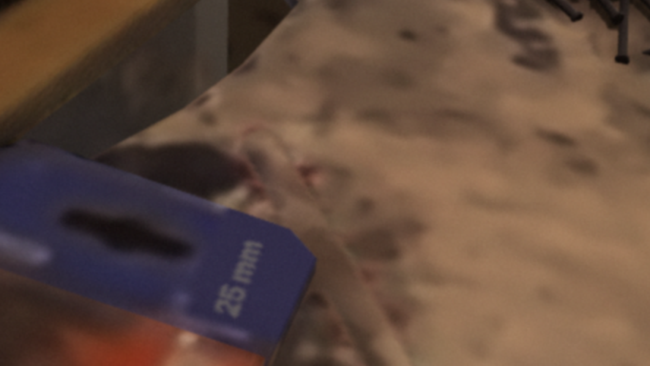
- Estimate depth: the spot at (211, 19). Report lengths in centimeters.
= 67.3
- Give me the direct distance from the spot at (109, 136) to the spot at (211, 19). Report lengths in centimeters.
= 8.2
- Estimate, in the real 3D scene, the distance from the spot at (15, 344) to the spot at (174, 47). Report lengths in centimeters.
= 47.0
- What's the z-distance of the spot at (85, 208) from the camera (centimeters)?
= 23.8
